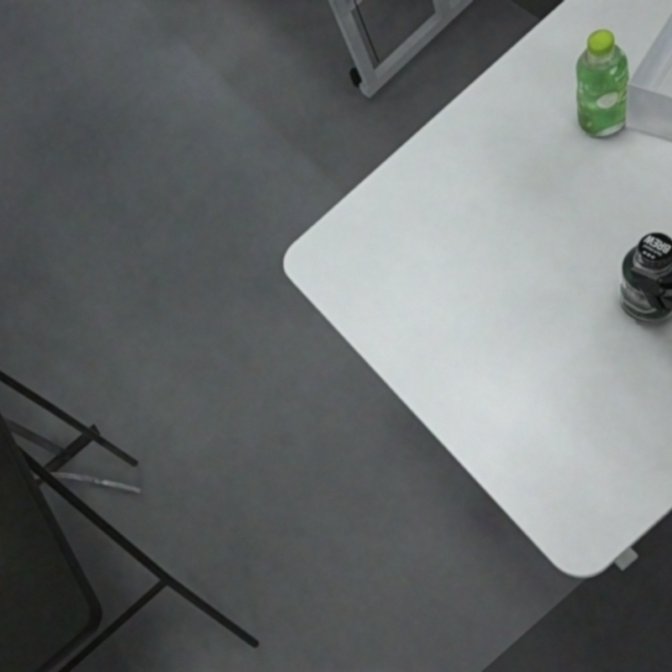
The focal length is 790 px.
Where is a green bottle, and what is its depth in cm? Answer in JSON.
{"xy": [605, 101], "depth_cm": 98.7}
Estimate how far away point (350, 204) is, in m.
1.149
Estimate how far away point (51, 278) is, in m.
2.337
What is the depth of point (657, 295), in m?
0.785
